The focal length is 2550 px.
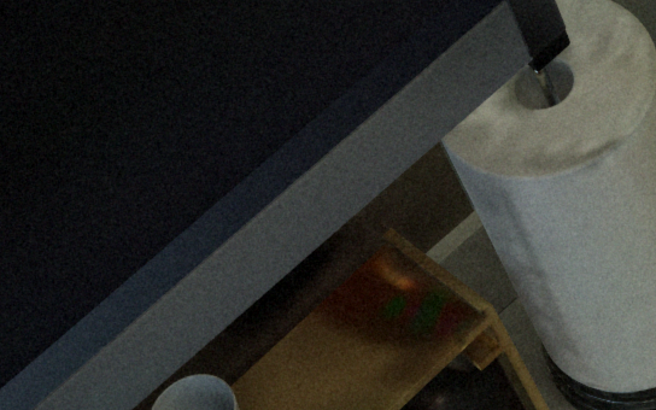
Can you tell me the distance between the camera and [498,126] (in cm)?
167.3

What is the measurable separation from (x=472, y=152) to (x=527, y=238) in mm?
78

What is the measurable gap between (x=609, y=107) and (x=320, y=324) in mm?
280

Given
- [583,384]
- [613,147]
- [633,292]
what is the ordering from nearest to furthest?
[613,147] → [633,292] → [583,384]

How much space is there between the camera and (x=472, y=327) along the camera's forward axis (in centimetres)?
175.2

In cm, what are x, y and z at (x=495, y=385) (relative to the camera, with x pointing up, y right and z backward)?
(-12.8, 11.9, -181.5)

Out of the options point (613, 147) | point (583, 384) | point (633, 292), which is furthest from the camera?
point (583, 384)

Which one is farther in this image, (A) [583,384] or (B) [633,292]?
(A) [583,384]

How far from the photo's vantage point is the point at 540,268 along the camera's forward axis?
1734 millimetres

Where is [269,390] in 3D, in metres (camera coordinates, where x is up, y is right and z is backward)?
(-0.129, -0.041, -1.779)

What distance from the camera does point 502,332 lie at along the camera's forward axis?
5.812 ft

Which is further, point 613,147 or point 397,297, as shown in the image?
point 397,297

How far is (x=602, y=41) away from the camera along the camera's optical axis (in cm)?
168.4

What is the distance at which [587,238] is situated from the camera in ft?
5.55

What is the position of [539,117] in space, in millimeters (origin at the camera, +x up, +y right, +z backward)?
(57, 138, -1665)

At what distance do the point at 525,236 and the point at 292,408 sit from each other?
0.20m

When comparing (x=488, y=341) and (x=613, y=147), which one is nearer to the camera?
(x=613, y=147)

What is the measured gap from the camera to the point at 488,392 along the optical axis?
71.46 inches

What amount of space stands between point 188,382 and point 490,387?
0.729 feet

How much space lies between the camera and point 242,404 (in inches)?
70.07

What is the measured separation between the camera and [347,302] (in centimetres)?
180.0

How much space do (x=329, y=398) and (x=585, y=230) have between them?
0.714 ft

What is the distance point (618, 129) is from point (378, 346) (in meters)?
0.25
